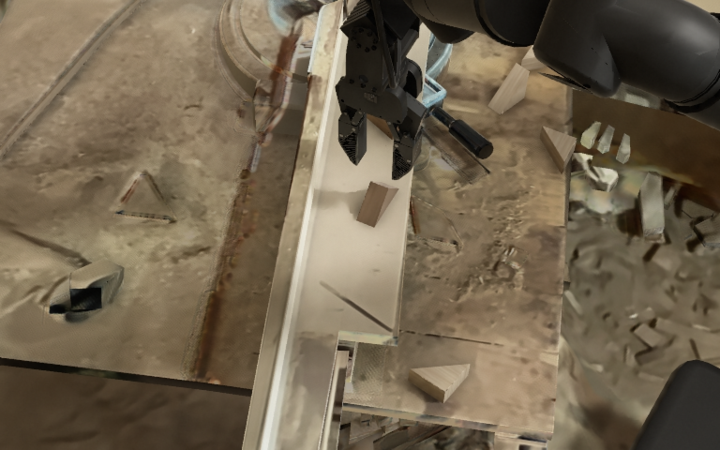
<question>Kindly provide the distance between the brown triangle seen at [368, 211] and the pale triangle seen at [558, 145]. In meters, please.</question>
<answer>Roughly 0.32 m in a straight line.</answer>
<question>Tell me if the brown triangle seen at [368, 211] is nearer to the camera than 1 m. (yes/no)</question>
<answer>No</answer>
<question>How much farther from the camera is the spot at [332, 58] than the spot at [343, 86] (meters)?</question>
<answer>0.24 m.</answer>
